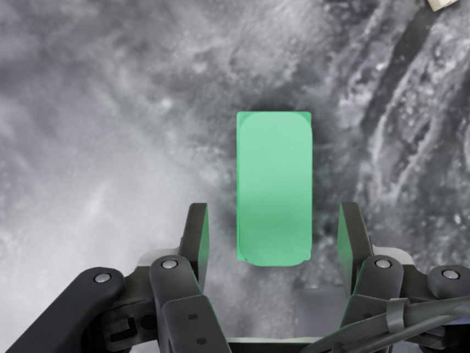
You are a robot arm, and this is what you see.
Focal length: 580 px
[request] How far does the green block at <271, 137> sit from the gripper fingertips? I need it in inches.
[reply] 1.3 in away.
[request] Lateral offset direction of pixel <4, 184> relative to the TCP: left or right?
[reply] Easy: left.
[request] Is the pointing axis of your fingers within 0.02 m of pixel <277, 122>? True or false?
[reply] false
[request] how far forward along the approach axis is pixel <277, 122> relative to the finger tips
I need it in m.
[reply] Close to 0.023 m.
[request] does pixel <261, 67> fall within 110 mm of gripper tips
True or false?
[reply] true
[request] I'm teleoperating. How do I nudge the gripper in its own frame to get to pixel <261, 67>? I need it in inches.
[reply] Go 0.2 in to the left, 1.7 in up and 2.7 in forward.
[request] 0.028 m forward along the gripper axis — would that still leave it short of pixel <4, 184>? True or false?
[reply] true
